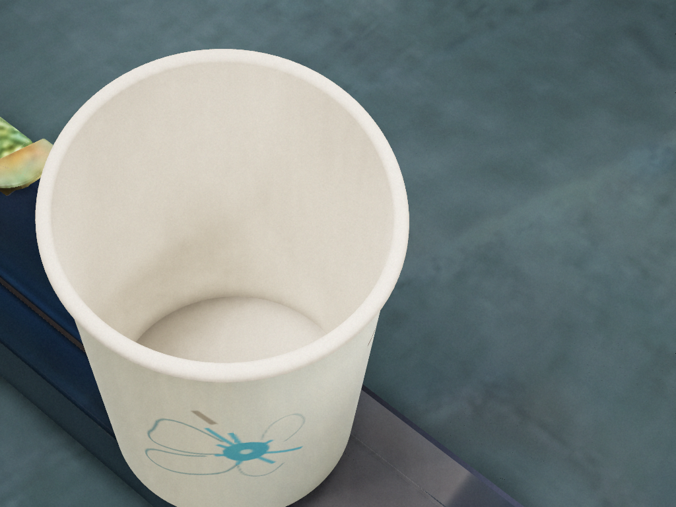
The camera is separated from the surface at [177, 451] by 277 mm.
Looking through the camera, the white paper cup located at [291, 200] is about 304 mm away.
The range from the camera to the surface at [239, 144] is 295 mm.
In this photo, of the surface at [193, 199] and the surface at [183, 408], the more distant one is the surface at [193, 199].
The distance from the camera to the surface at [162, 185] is 299 mm.
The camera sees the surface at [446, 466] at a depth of 317 mm.
